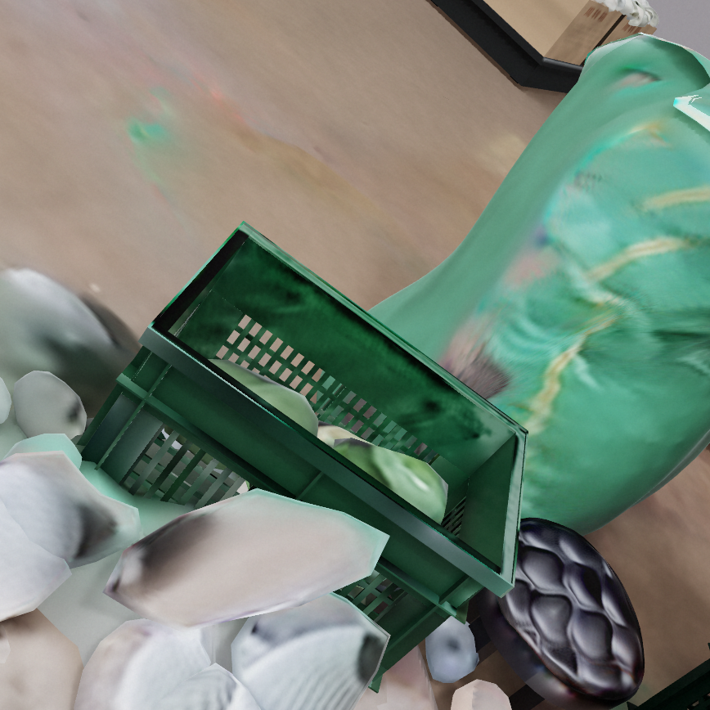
<question>Estimate the camera's range to the point at [344, 581]. I need it in millimetres. Number only.</question>
<answer>1128</answer>
<question>the camera and the netted mango at pixel [101, 698] less than 800 mm apart?</question>
<answer>no</answer>
<question>what is distance of the green plastic crate at pixel [446, 417] to the camera
I need it in millimetres. Number only.</question>
<answer>1433</answer>
<question>What's the depth of the point at [657, 204] in this frame? I need it in millimetres. Number only.</question>
<answer>1376</answer>
<question>Which is the closer of the two, the point at [563, 284] or the point at [456, 581]?</question>
<answer>point at [456, 581]</answer>
<question>In this picture, how far from the camera is the point at [505, 565]? I need it in millimetres. Number only.</question>
<answer>1160</answer>
<question>How far back from the lens is the point at [7, 473]? I need it in millimetres. Number only.</question>
<answer>1068</answer>
